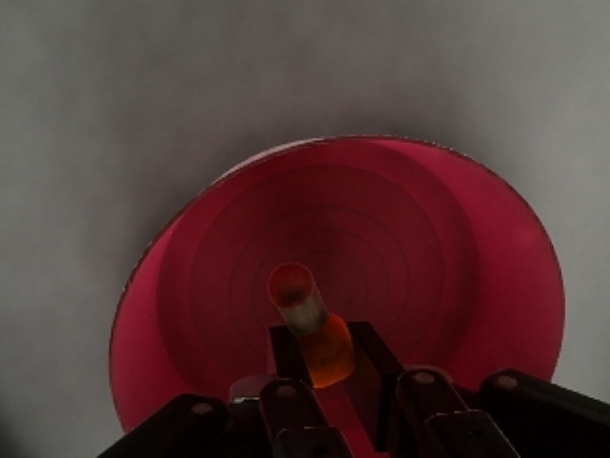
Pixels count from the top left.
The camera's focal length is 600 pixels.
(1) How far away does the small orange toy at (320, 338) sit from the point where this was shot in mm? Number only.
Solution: 154
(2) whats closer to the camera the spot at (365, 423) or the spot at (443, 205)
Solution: spot at (365, 423)
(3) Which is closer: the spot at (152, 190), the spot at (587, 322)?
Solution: spot at (152, 190)
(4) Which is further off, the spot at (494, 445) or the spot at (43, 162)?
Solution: spot at (43, 162)
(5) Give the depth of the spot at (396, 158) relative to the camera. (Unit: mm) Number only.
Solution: 176
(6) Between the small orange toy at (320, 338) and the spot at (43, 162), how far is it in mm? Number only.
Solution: 95
